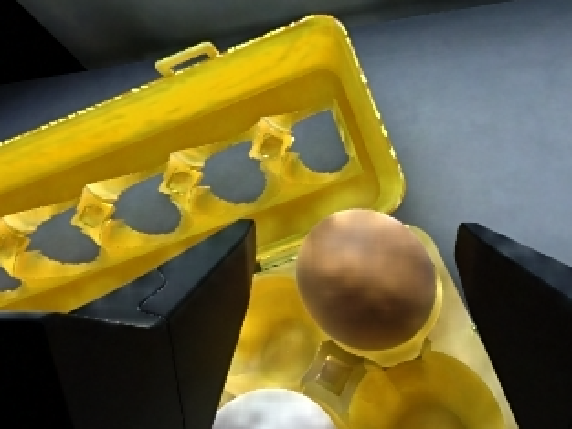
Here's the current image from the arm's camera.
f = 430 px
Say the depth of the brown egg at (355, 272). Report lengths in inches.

4.6 inches

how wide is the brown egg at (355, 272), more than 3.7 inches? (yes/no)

no

